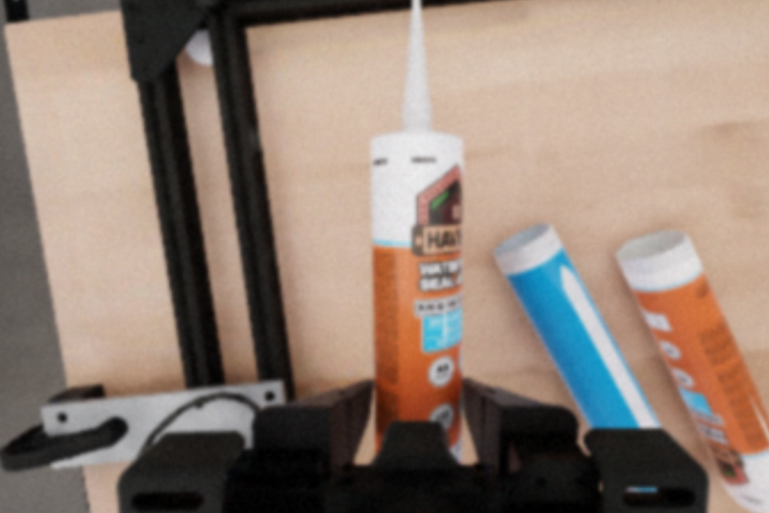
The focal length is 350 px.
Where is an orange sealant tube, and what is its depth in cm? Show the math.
Pixel: (408, 280)
Endpoints: (373, 227), (462, 227)
Apparent size = 462 − 373 = 89 px
Physical size ≈ 4.4 cm
Depth = focal length × physical size / apparent size = 350 × 4.4 / 89 = 17.3 cm
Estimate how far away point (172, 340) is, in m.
0.29
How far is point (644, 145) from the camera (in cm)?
27.8
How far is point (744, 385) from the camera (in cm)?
24.3
